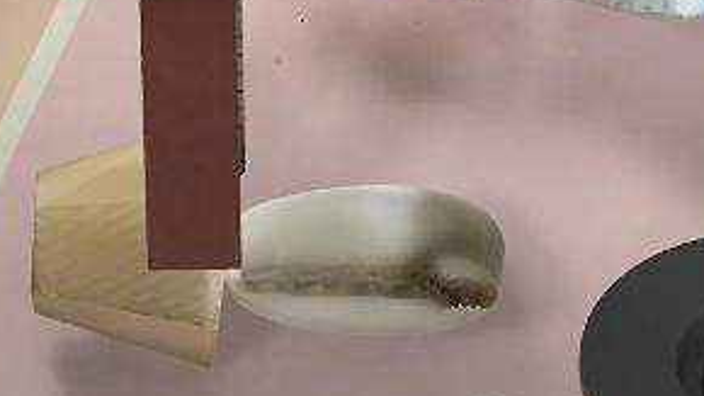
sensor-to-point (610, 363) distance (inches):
36.8
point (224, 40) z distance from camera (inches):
36.9
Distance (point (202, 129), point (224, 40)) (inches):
0.8
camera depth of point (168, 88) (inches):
37.0
